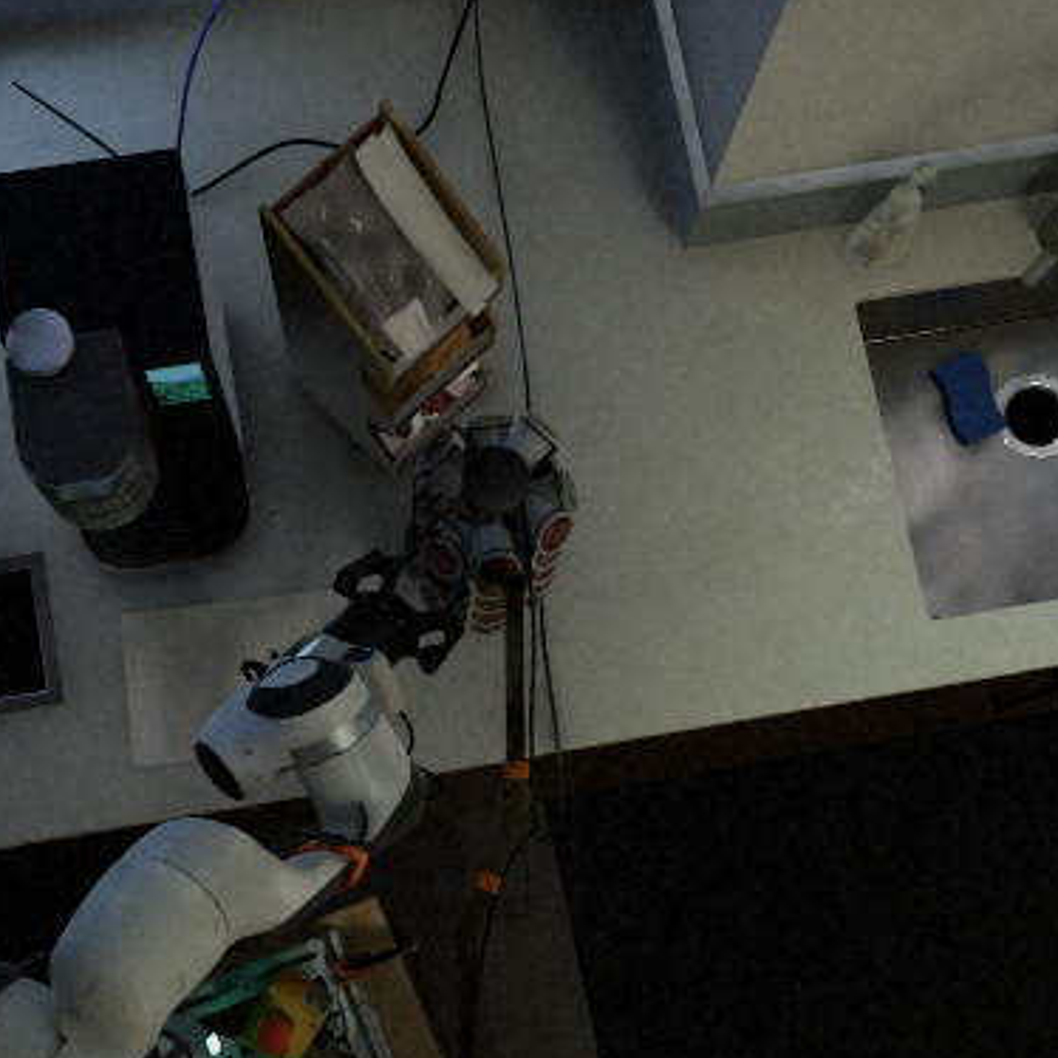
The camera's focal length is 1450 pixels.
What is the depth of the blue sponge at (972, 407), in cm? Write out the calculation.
Actual size ≈ 11.5 cm
Endpoints: (953, 359), (985, 438)
Size in the image = √((985 - 953)² + (438 - 359)²) = 85 px
Depth = focal length × actual size / size in the image = 1450 × 11.5 / 85 = 196.2 cm
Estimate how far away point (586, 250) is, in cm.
181.0
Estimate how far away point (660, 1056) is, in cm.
249.2
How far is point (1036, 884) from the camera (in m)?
2.55
